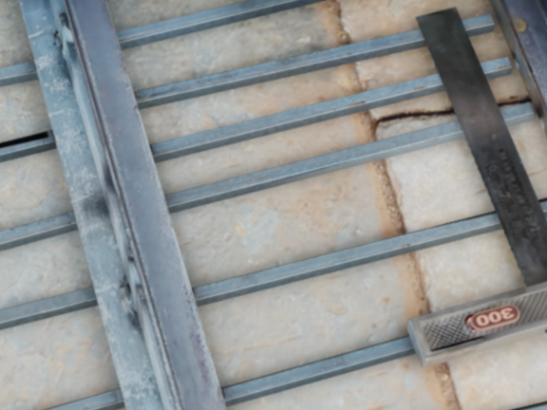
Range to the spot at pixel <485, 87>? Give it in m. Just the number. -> 1.54
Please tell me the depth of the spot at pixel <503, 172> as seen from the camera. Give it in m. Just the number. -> 1.50
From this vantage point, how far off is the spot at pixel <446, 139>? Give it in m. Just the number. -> 1.53
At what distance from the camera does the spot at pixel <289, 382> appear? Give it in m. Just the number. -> 1.42
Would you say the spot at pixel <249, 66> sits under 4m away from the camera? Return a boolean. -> True
